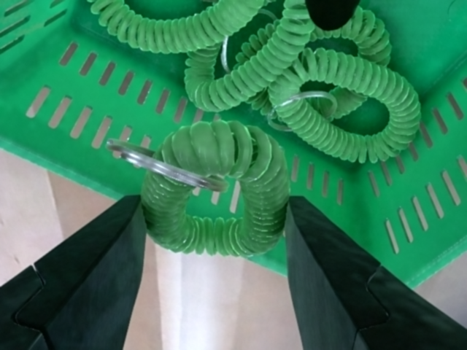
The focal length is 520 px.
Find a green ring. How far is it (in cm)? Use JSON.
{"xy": [241, 144], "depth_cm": 9.4}
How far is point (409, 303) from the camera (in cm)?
7.5
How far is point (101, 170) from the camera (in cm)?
16.0
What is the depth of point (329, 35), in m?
0.167
